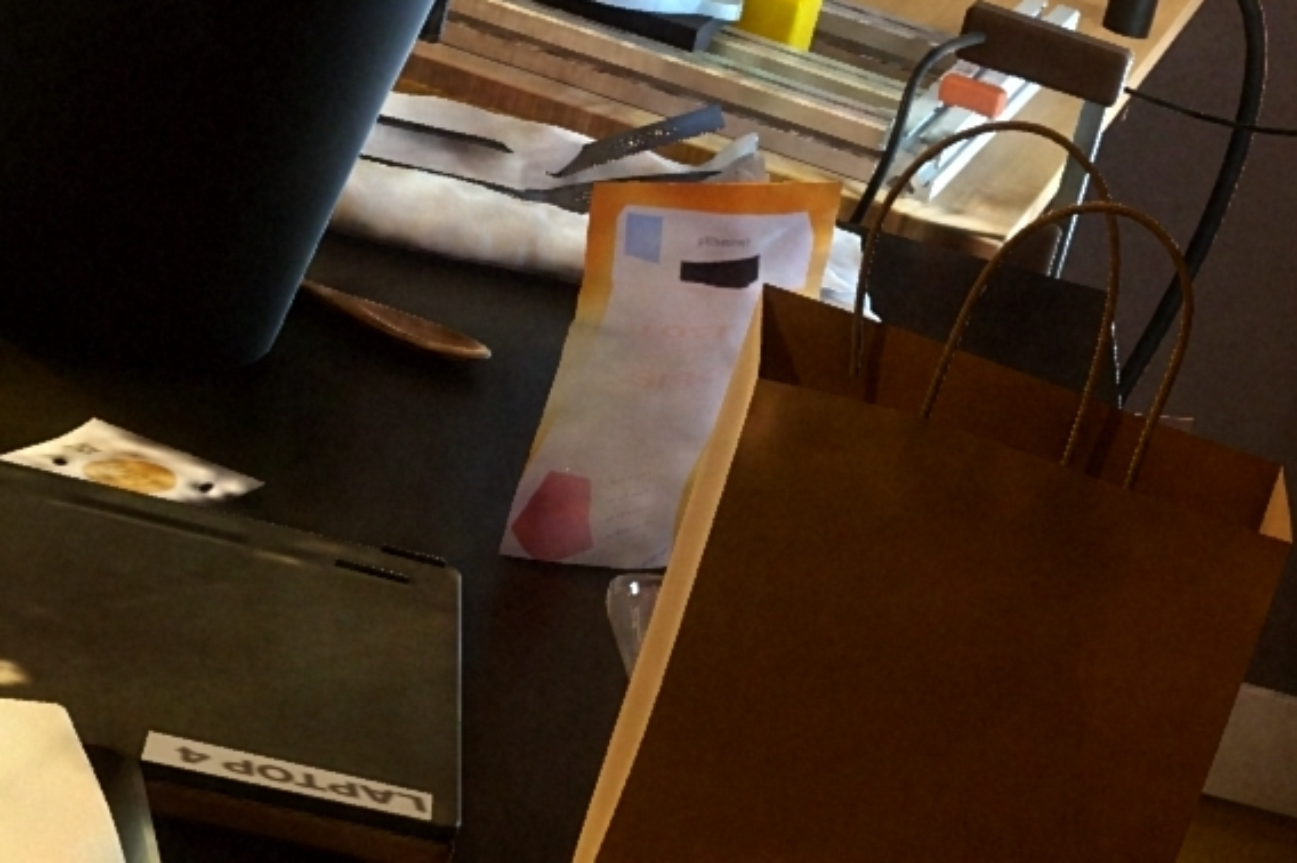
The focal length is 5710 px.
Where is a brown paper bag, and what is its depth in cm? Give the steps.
Location: (1028, 565)
Endpoints: (703, 458), (1255, 642)
Apparent size = √((1255 - 703)² + (642 - 458)²) = 582 px
Actual size ≈ 22.5 cm
Distance = focal length × actual size / apparent size = 5710 × 22.5 / 582 = 220.7 cm
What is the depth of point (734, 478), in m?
2.152
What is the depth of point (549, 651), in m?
2.574
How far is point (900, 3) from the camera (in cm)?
386.3
